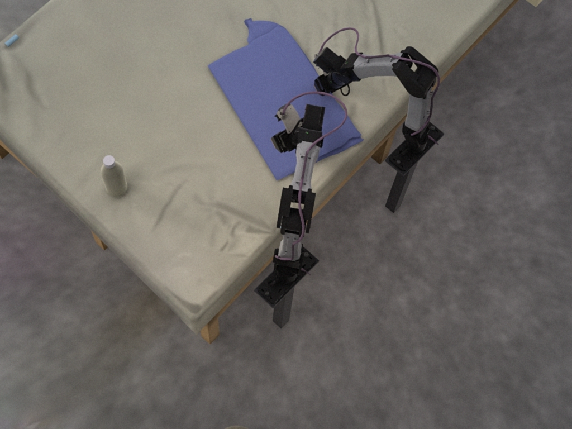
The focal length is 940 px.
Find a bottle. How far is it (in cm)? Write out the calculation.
Location: (108, 175)
Edges: (102, 179), (123, 172)
Span in the image = sqrt((123 - 102)**2 + (179 - 172)**2) = 22 px
Physical span ~ 6.7 cm
Distance from the camera = focal length * physical span / span in the image = 940 * 6.7 / 22 = 286.3 cm
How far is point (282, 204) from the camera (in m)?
2.50
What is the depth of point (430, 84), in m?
2.73
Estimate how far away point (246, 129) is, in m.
3.08
